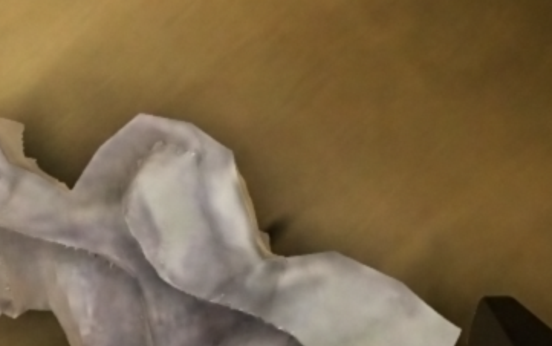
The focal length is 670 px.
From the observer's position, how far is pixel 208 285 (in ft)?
0.30

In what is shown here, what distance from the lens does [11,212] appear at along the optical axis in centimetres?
8.9

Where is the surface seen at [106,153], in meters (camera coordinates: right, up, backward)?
(-0.023, 0.003, -0.090)

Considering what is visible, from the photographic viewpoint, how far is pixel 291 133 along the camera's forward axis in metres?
0.13

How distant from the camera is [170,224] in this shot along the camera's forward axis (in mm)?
86

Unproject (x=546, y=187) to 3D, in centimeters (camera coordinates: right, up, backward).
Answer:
(5.1, -0.3, -13.4)

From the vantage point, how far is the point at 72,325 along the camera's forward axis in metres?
0.10

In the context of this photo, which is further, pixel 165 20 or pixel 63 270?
pixel 165 20

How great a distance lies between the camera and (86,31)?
130 mm

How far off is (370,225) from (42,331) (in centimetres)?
6.6

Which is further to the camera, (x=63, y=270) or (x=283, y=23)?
(x=283, y=23)

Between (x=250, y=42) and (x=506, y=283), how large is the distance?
6.7 cm

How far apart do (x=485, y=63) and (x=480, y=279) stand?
41 mm

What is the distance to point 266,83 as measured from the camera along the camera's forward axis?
13.2cm

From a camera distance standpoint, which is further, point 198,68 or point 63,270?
point 198,68

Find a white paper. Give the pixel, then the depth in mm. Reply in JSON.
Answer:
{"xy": [201, 340], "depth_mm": 97}

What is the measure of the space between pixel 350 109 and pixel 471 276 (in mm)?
39

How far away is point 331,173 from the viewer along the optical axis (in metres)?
0.13
